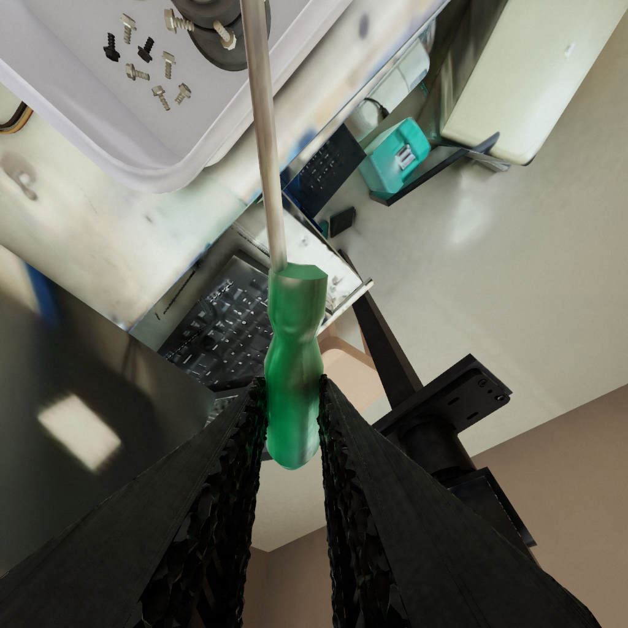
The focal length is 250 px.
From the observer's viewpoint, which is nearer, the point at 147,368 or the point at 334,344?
the point at 147,368

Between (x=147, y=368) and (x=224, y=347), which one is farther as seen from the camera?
(x=224, y=347)

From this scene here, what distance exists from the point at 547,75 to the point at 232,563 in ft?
3.19

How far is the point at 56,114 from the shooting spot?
0.10m

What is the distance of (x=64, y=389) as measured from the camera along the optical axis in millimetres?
176

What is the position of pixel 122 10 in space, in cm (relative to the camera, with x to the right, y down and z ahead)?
(-10.4, -16.5, 13.5)

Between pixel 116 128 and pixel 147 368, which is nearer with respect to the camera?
pixel 116 128

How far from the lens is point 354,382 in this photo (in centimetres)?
75.8

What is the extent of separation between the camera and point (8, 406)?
0.491ft

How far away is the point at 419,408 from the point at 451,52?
0.98 metres

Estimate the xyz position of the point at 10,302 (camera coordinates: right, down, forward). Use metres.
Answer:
(-0.219, -0.008, 0.179)

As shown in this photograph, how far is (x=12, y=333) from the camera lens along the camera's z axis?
0.558 feet

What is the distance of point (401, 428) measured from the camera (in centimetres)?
30.1

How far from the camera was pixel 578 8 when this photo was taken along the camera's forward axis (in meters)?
0.52

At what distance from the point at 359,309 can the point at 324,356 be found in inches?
7.55

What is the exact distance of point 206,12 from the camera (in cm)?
10.4

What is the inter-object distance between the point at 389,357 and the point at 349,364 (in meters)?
0.33
